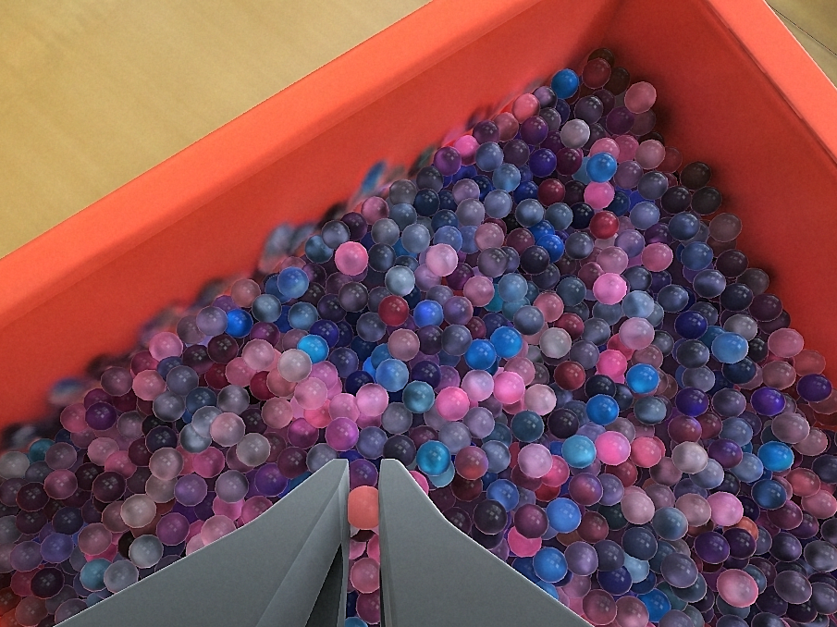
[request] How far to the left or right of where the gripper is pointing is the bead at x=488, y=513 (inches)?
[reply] Right: 1.0 inches.
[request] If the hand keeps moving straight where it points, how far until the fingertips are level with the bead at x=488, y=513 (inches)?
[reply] Around 0.6 inches.
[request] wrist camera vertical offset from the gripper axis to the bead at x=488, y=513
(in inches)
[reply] Down: 0.7 inches.
